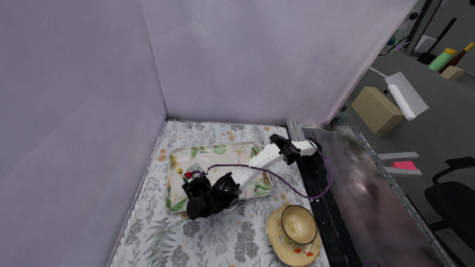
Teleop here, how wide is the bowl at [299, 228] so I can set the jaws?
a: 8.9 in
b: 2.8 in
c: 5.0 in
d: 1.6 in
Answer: c
